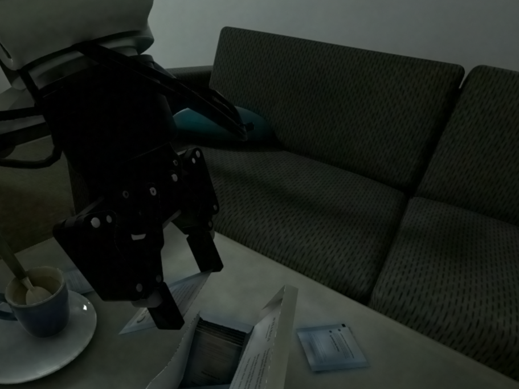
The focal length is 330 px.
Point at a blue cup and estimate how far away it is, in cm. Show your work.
Location: (48, 321)
Edges: (14, 277), (50, 337)
Apparent span = sqrt((50 - 14)**2 + (337 - 277)**2) = 70 px
Actual span ~ 8.3 cm
Distance from the camera = focal length * actual span / apparent span = 330 * 8.3 / 70 = 39.1 cm
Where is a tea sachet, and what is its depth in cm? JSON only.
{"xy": [340, 352], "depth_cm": 44.4}
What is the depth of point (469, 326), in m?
0.55
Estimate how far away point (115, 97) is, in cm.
18.3
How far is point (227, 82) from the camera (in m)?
1.16
